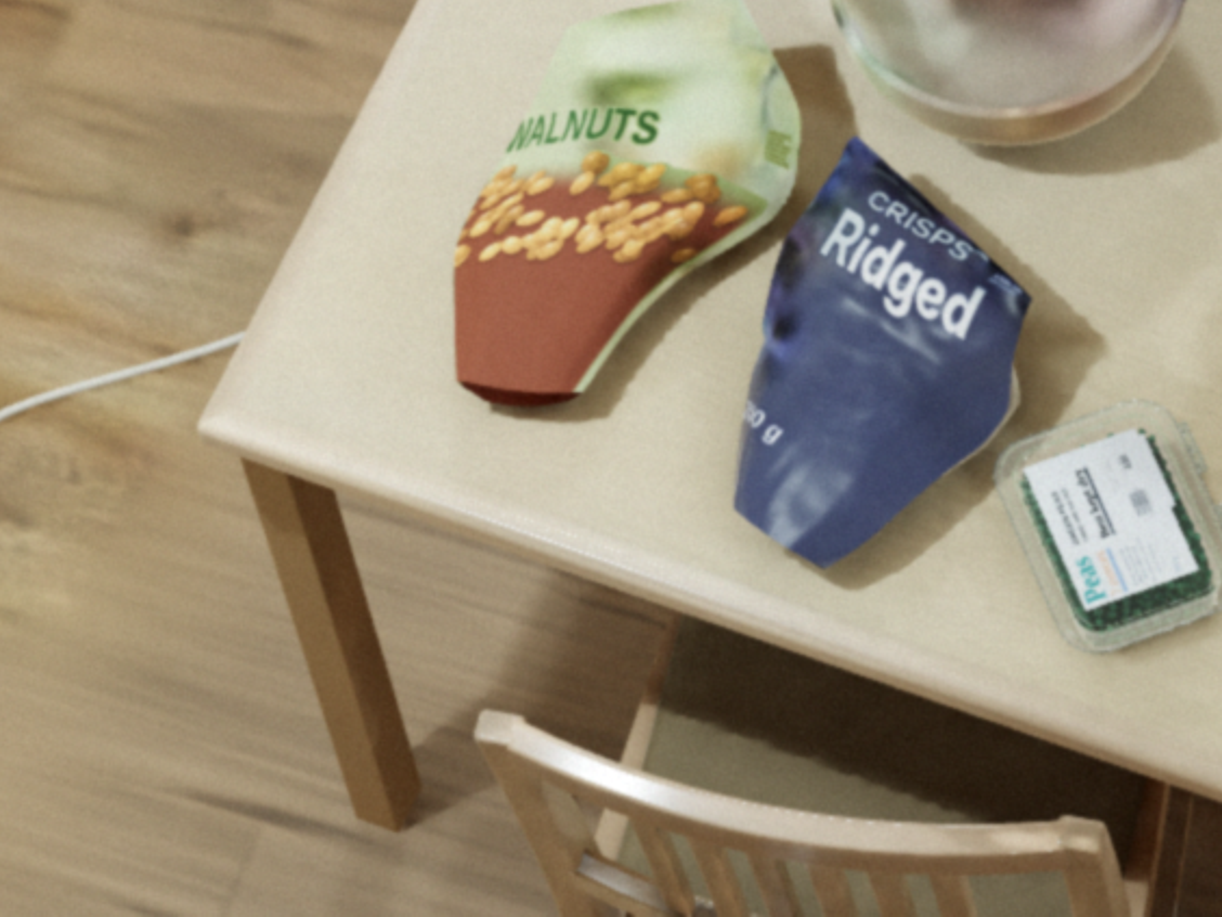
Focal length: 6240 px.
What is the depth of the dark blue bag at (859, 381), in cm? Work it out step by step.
Actual span ≈ 27.5 cm
Edges: (761, 530), (961, 229)
Apparent span = √((961 - 761)² + (530 - 229)²) = 361 px
Depth = focal length · actual span / apparent span = 6240 · 27.5 / 361 = 475.3 cm
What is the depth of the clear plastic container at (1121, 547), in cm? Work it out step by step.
Actual span ≈ 14.4 cm
Edges: (1029, 564), (1206, 487)
Apparent span = √((1206 - 1029)² + (564 - 487)²) = 193 px
Depth = focal length · actual span / apparent span = 6240 · 14.4 / 193 = 465.6 cm
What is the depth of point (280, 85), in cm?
579.1
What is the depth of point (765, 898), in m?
4.62
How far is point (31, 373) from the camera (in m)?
5.66
